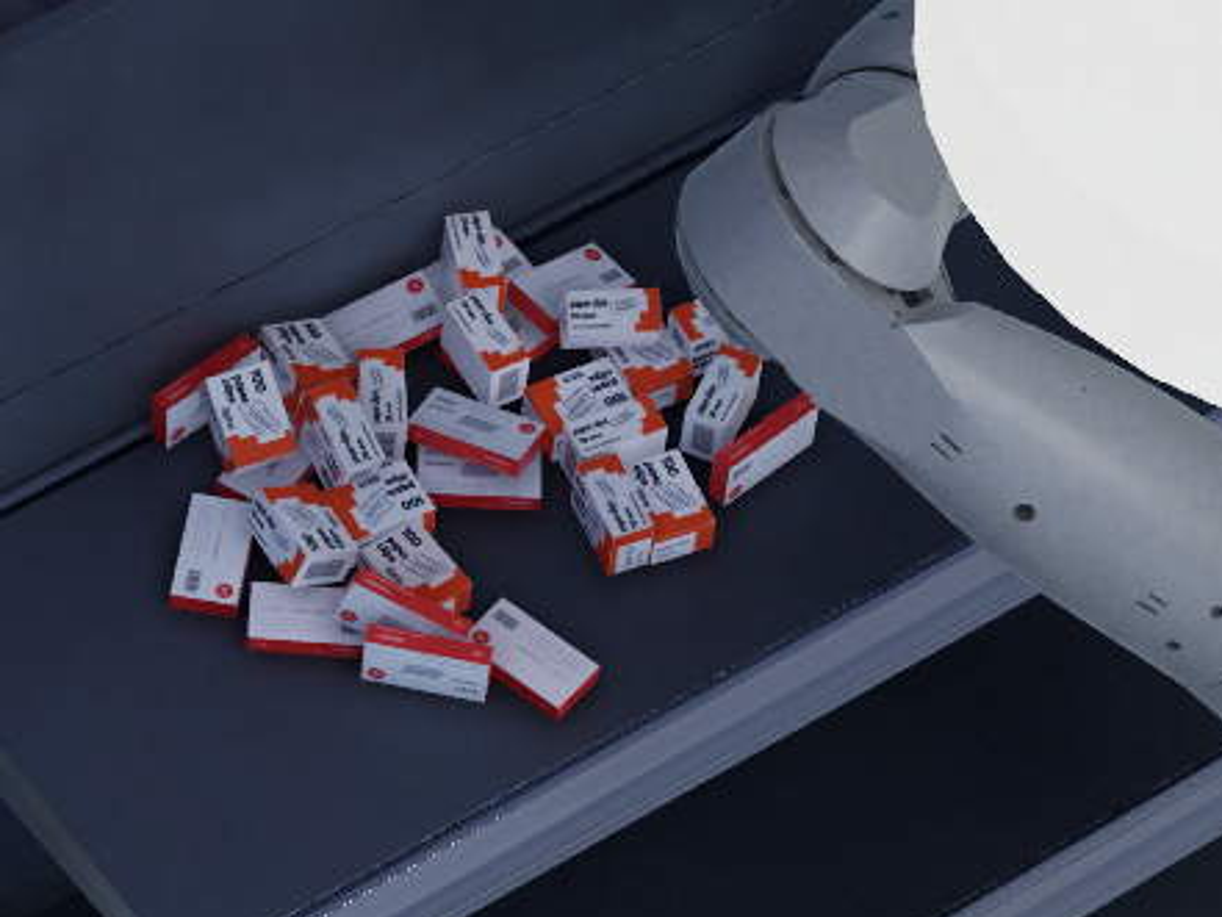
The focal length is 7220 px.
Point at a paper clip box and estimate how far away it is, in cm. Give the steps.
Pixel: (281, 519)
Edges: (269, 487), (332, 581)
Span in the image = √((332 − 269)² + (581 − 487)²) = 113 px
True span ≈ 6.1 cm
Distance = focal length × true span ÷ span in the image = 7220 × 6.1 ÷ 113 = 389.8 cm
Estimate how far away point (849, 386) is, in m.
3.382
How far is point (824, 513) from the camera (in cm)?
395.0
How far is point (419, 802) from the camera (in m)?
3.816
